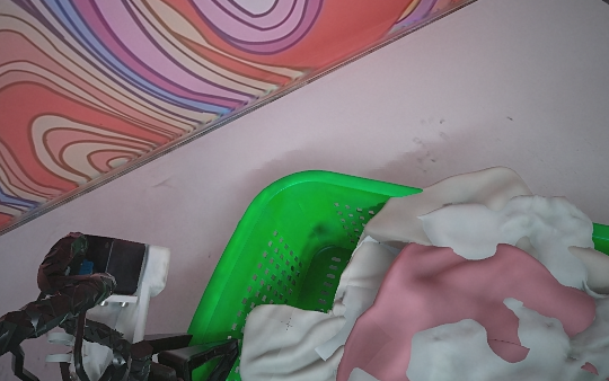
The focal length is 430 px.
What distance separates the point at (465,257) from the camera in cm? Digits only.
30.6
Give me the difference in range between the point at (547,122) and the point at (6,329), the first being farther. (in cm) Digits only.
36.3
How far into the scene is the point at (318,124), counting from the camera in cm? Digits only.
54.2
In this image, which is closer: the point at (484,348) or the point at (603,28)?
point at (484,348)
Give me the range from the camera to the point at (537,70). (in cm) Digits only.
52.0
